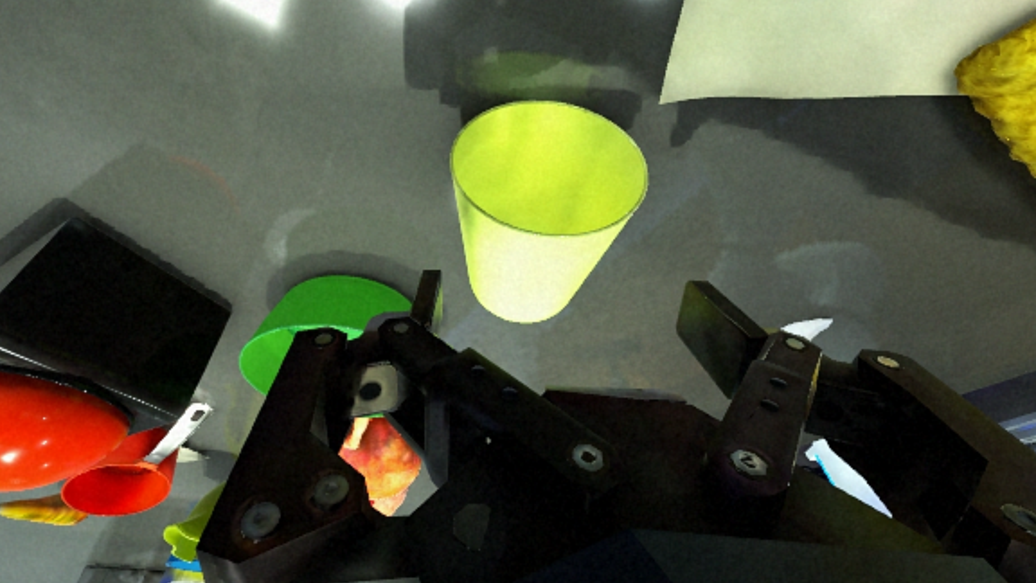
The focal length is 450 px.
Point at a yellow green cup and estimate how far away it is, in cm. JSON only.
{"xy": [518, 171], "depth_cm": 22.3}
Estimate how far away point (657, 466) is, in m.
0.078
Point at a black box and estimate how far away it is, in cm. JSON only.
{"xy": [47, 380], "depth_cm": 21.6}
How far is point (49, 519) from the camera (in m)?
0.560
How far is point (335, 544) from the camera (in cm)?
6.7
